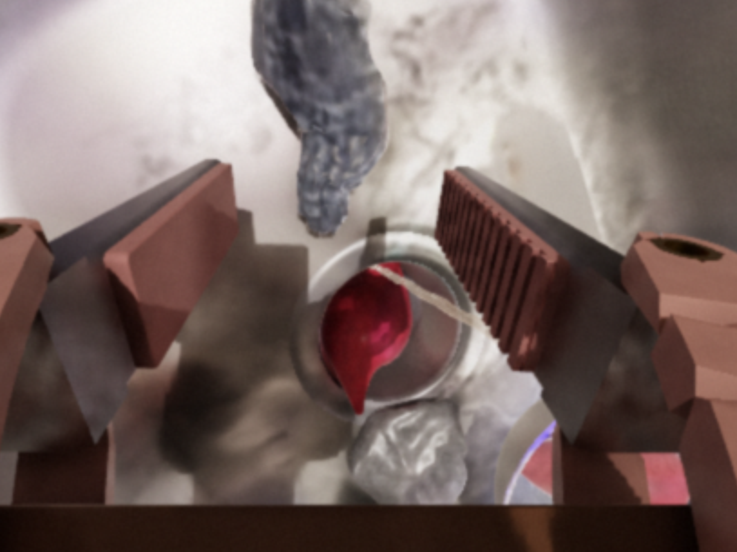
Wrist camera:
The point at (379, 131) has a depth from the camera of 6.1 inches.
Straight-line distance, the point at (379, 131) to the point at (527, 420): 6.3 inches.
The photo places the point at (198, 344) at a depth of 7.0 inches.
From where the picture was taken, the point at (17, 76) is about 5.3 inches away.
Comparing the point at (527, 420) and the point at (57, 274), the more distant object is the point at (527, 420).
Going straight from the point at (198, 344) to the point at (17, 76) covers 4.9 inches.
